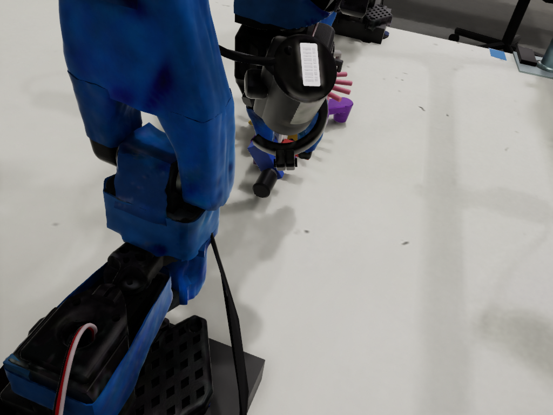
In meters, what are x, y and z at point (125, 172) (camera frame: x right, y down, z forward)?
(-0.071, -0.016, 0.238)

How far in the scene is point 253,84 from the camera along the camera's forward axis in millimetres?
247

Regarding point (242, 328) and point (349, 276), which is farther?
point (349, 276)

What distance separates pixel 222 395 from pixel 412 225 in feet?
0.797

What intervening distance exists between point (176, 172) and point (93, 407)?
107 mm

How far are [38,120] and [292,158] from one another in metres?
0.339

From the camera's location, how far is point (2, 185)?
0.422m

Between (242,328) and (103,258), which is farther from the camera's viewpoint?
(103,258)

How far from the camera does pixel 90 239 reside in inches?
15.25

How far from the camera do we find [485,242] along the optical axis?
0.441 m

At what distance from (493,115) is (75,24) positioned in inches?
22.20

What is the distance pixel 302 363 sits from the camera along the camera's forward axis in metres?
0.326

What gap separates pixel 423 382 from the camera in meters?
0.327

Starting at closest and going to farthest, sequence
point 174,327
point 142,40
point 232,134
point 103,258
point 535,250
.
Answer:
1. point 142,40
2. point 232,134
3. point 174,327
4. point 103,258
5. point 535,250

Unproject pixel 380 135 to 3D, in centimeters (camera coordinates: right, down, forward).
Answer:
(11.6, -8.0, 56.0)

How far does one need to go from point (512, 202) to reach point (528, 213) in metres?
0.018

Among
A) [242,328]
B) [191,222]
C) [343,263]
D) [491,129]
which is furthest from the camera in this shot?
[491,129]

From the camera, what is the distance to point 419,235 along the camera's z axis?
17.23 inches

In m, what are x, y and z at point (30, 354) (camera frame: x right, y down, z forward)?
(-0.104, 0.062, 0.213)

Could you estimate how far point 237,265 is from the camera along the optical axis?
0.385m

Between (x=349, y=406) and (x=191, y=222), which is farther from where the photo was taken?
(x=349, y=406)

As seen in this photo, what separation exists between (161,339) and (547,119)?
57.3 cm

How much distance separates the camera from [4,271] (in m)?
0.354
